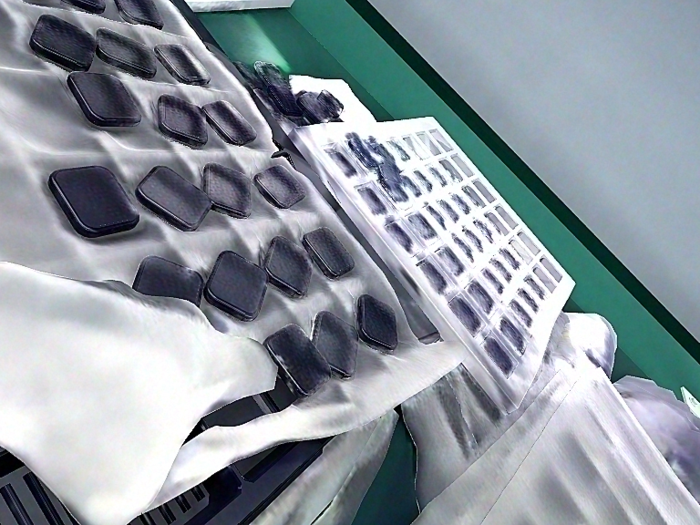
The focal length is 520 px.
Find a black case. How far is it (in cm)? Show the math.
Location: (300, 375)
Opposite edges: (275, 331), (318, 389)
Apparent size = sqrt((318 - 275)**2 + (389 - 331)**2) = 72 px
Physical size ~ 4.5 cm
Distance from the camera = focal length * physical size / apparent size = 520 * 4.5 / 72 = 32.5 cm
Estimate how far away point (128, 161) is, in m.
0.343
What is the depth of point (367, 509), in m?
0.386
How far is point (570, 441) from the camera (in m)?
0.527
